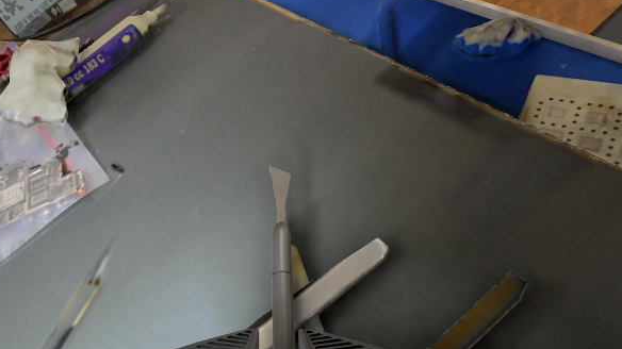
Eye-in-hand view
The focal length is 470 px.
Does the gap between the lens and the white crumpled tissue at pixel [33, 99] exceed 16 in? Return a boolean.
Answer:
false
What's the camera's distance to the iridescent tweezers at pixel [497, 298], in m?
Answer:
Estimated at 0.152 m.
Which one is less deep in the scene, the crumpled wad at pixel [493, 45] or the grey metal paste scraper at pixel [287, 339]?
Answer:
The grey metal paste scraper is nearer the lens.
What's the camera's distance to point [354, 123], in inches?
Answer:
9.1 in.
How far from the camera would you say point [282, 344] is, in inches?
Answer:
Looks like 6.2 in.
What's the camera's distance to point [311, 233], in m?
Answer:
Looks like 0.200 m.
